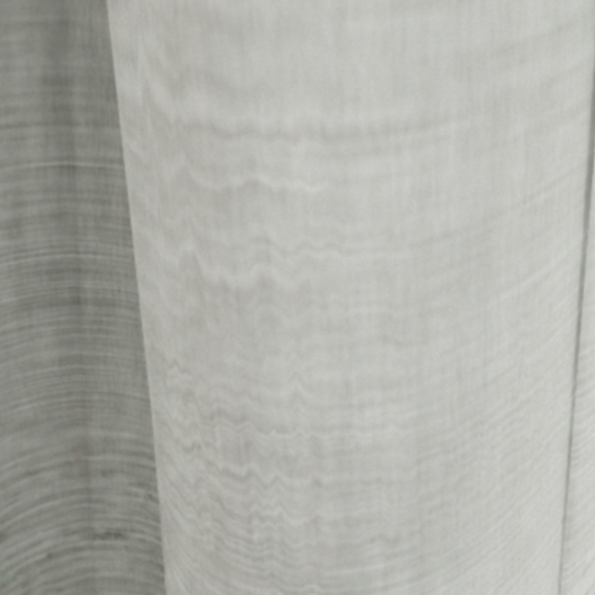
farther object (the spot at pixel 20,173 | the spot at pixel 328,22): The spot at pixel 20,173
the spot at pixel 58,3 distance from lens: 9.8 in
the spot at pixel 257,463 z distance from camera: 6.5 in
